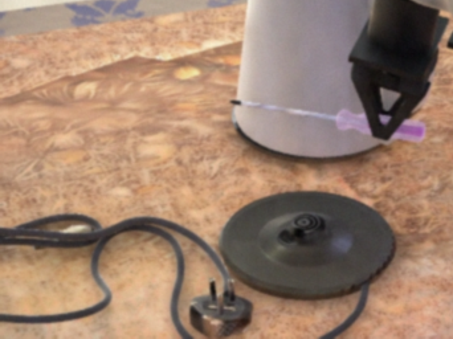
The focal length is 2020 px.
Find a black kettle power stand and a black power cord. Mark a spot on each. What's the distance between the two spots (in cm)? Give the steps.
Black kettle power stand: at (329, 239), depth ≈ 179.3 cm
Black power cord: at (237, 310), depth ≈ 171.0 cm
Difference across the image ≈ 9.5 cm
Depth difference = 179.3 − 171.0 = 8.3 cm
Total distance = √(difference across the image² + depth difference²) = √(9.5² + 8.3²) = 12.6 cm
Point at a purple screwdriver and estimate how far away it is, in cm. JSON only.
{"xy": [360, 125], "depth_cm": 178.7}
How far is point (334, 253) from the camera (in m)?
1.777
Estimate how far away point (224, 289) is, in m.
1.729
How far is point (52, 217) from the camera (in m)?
1.835
